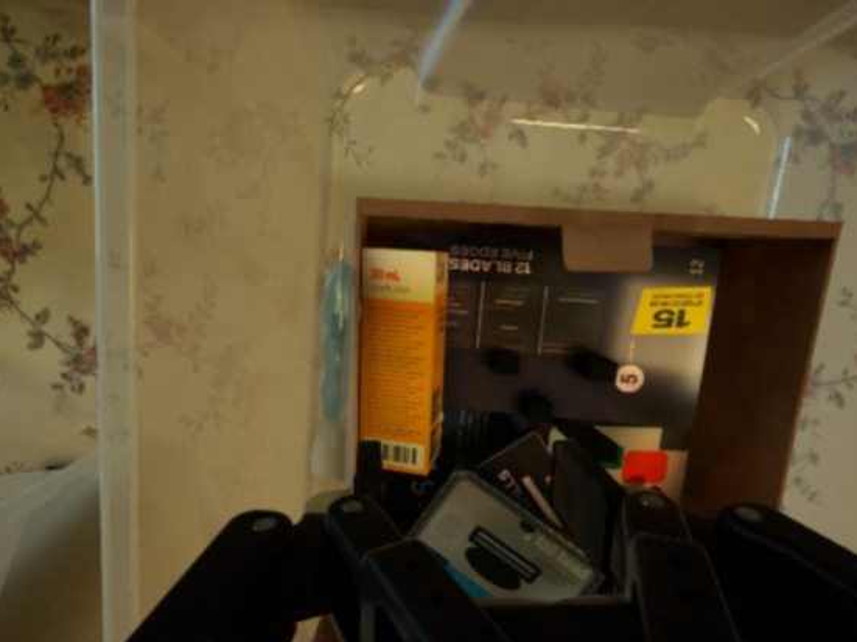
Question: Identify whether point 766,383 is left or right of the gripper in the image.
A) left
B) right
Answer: B

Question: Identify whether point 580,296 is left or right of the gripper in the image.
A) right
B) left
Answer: A

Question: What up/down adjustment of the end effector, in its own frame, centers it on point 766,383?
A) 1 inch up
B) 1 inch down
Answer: B

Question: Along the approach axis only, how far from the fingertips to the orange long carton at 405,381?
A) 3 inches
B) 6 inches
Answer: B

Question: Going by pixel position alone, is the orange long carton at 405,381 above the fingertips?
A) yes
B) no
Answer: A

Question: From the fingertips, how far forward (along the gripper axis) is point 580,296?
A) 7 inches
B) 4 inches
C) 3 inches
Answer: A

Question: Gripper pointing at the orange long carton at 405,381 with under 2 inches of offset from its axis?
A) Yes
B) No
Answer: A

